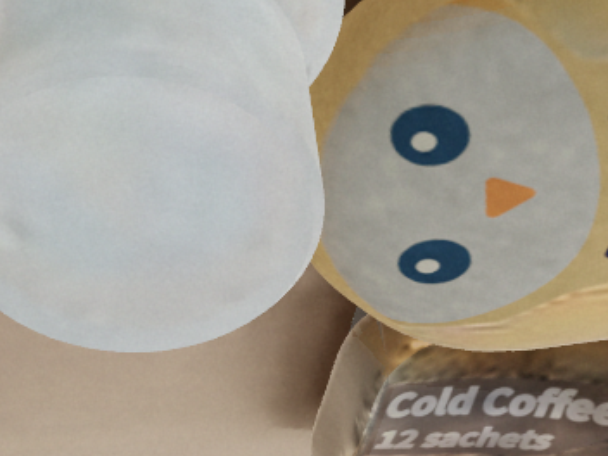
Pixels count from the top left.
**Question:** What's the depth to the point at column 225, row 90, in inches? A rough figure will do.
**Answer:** 4 inches.

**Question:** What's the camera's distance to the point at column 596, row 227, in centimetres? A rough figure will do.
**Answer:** 22 centimetres.

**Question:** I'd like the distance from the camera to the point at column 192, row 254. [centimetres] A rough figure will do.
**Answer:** 10 centimetres.

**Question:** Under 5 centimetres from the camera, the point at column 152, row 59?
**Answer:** No.

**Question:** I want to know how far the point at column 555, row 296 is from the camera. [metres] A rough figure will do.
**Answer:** 0.24 metres.

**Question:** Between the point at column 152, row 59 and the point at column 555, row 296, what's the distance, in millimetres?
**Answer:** 166 millimetres.

